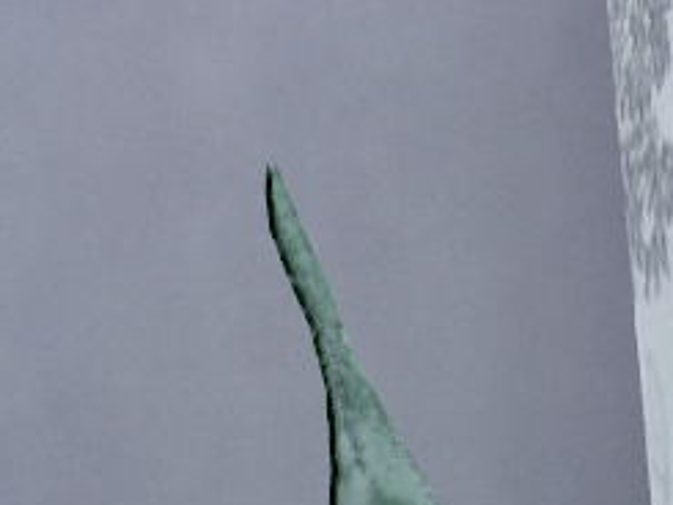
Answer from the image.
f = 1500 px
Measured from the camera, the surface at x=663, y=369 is 28 cm away.
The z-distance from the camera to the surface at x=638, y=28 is 28 cm.
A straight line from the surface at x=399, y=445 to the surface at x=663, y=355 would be 20 cm long.
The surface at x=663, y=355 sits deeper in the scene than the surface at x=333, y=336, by 19 cm.
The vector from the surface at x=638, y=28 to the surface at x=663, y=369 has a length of 6 cm.
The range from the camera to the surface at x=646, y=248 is 28 cm.
